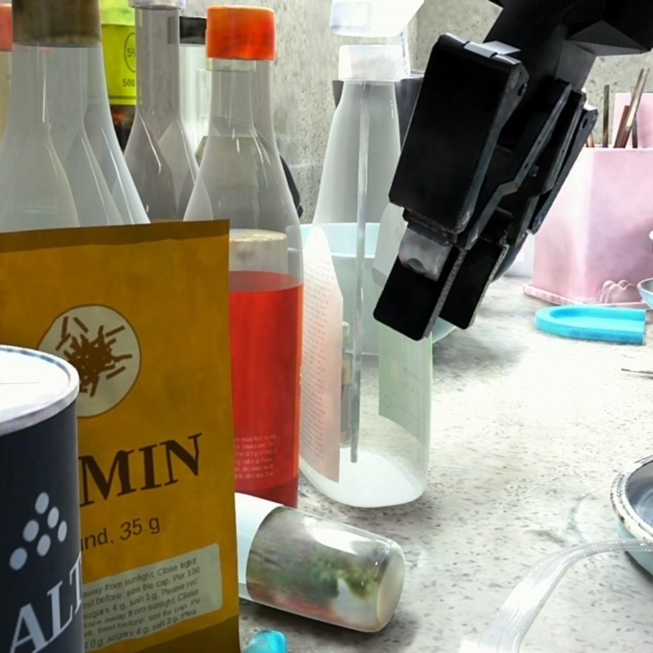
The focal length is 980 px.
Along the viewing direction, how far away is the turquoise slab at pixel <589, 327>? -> 35.8 inches
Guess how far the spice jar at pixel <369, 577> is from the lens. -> 15.0 inches
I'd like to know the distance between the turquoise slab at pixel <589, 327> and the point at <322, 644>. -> 23.3 inches
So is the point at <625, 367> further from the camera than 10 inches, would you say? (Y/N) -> Y
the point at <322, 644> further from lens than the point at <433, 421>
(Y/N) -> N
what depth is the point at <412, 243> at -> 13.5 inches
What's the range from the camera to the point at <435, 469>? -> 22.7 inches
